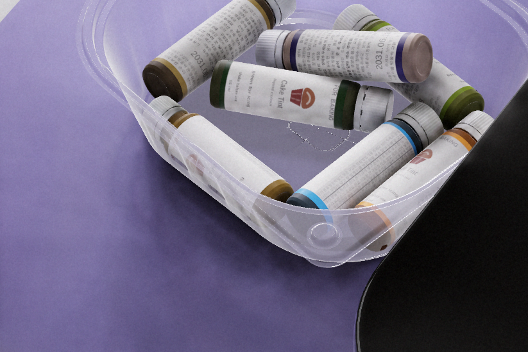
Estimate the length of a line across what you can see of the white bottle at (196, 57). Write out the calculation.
True size ≈ 6.8 cm
Edges: (150, 92), (268, 4)
Apparent size = √((268 − 150)² + (92 − 4)²) = 147 px
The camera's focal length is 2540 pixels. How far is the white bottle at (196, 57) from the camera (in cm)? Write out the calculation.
Depth = focal length × true size ÷ apparent size = 2540 × 6.8 ÷ 147 = 117.5 cm
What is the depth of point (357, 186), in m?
1.074
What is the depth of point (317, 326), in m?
1.054
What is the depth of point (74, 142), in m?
1.122
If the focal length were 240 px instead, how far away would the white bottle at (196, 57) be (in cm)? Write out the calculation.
Depth = focal length × true size ÷ apparent size = 240 × 6.8 ÷ 147 = 11.1 cm
